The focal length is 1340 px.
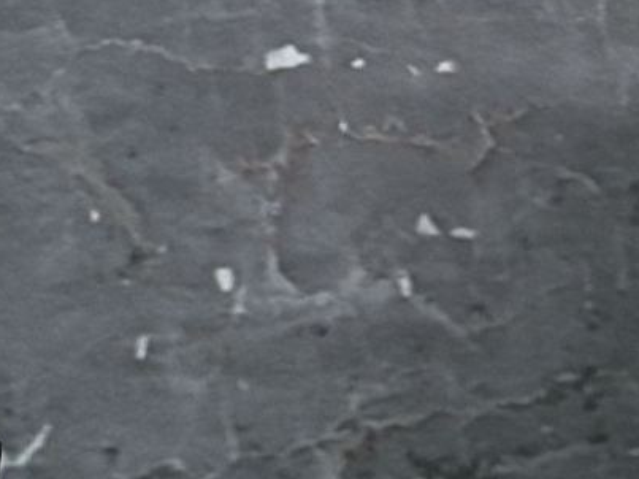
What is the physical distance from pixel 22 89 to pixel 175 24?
1.04 inches

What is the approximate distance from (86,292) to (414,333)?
0.051 meters

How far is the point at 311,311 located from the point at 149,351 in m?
0.025

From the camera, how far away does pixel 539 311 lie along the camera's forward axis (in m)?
0.199

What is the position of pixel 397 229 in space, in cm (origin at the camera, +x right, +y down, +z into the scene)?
(1.2, -0.2, 20.7)

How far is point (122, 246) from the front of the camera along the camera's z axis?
21.2 cm

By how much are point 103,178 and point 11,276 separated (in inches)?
0.81

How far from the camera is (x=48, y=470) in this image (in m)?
0.201

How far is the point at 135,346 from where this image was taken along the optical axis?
0.676 feet

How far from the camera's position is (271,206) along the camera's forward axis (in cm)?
21.1

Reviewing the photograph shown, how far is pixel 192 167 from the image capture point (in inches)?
8.49

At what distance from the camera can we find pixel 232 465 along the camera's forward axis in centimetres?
19.7

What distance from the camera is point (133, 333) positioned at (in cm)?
20.7

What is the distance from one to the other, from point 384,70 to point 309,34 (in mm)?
14

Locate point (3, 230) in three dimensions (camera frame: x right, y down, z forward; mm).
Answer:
(-48, -1, 216)

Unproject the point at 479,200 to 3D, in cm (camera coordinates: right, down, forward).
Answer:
(2.5, -0.6, 20.7)

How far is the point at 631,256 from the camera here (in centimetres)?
20.0
